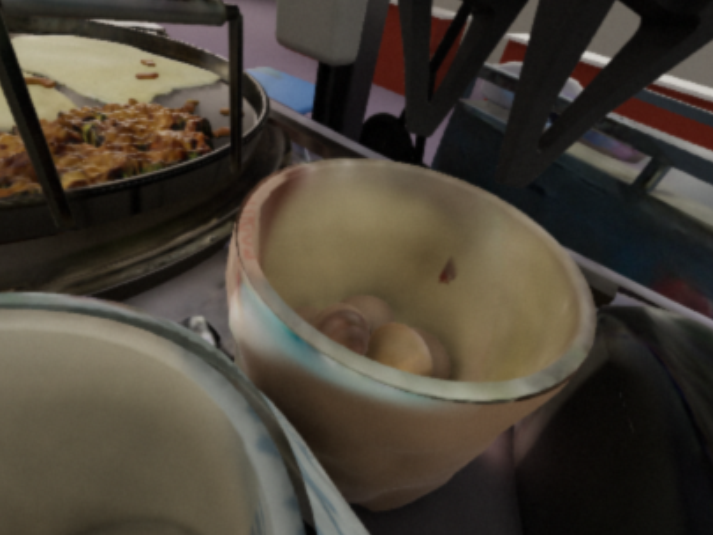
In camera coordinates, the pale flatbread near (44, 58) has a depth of 485mm.
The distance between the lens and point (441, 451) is 152mm.
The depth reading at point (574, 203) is 828mm.
